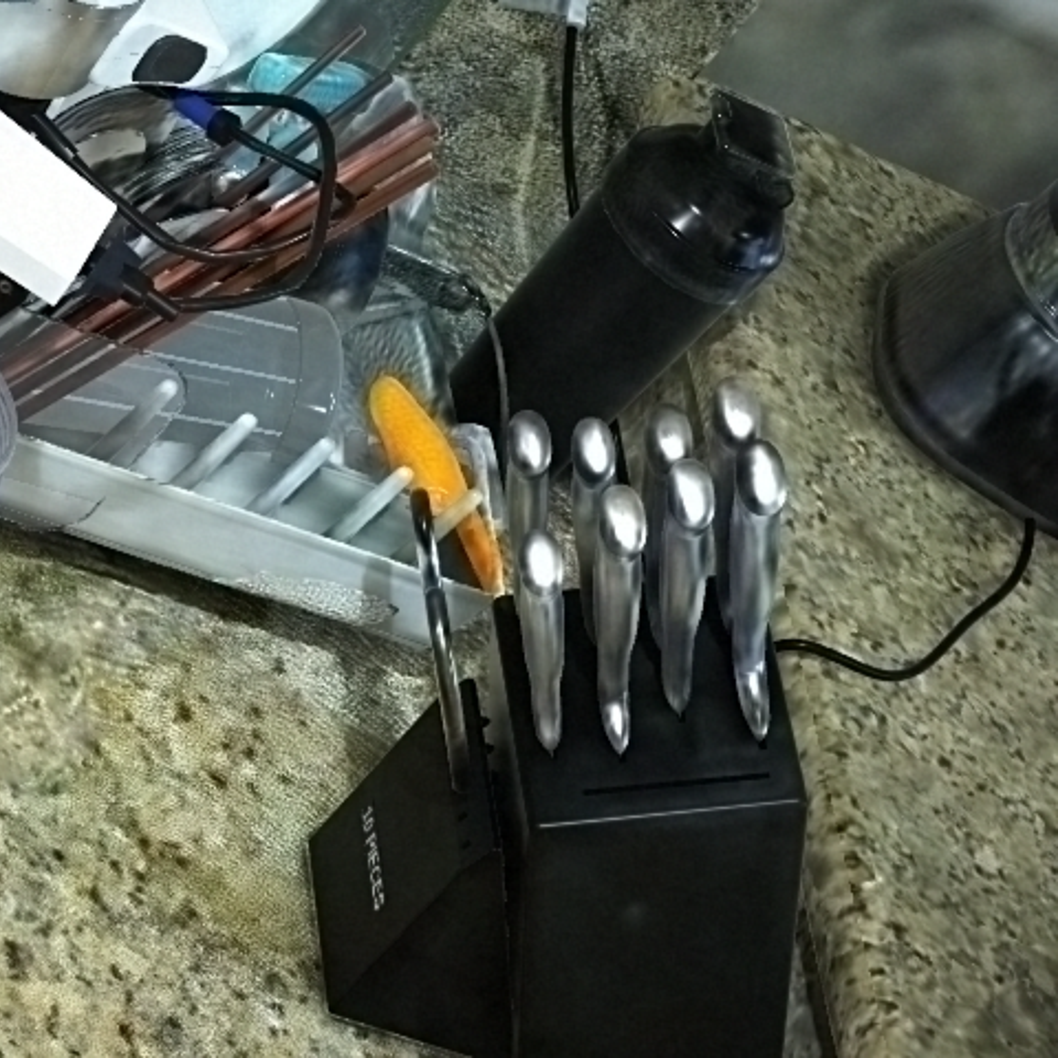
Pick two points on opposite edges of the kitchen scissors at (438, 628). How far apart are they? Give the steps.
True size ~ 12.3 cm
Endpoints: (417, 487), (464, 793)
Size in pixels = sqrt((464 - 417)**2 + (793 - 487)**2) = 310 px
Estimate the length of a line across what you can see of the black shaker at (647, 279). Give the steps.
True size ~ 8.2 cm
Endpoints: (580, 207), (700, 336)
Size in pixels = sqrt((700 - 580)**2 + (336 - 207)**2) = 176 px
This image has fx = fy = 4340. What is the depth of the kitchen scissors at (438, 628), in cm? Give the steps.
Depth = focal length * true size / size in pixels = 4340 * 12.3 / 310 = 172.2 cm
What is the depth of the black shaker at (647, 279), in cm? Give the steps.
Depth = focal length * true size / size in pixels = 4340 * 8.2 / 176 = 202.2 cm
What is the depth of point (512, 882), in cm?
177.3
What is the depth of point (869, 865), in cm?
188.1
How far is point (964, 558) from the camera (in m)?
2.087
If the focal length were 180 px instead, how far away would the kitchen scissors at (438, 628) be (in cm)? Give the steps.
Depth = focal length * true size / size in pixels = 180 * 12.3 / 310 = 7.1 cm
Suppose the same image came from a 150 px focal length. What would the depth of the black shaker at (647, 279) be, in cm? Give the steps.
Depth = focal length * true size / size in pixels = 150 * 8.2 / 176 = 7.0 cm
